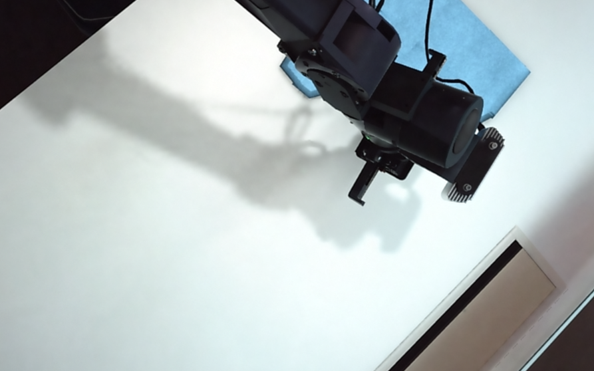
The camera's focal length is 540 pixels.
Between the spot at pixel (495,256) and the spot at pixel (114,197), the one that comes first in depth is the spot at pixel (114,197).
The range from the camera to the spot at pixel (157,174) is 65 cm.
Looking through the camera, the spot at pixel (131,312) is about 65 cm away.
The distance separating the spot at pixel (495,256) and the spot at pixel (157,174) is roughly 46 cm.
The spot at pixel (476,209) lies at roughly 74 cm from the camera.
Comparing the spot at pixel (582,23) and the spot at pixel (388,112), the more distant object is the spot at pixel (582,23).
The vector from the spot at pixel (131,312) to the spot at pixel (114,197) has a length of 14 cm.
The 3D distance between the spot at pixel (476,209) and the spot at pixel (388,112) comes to 38 cm.
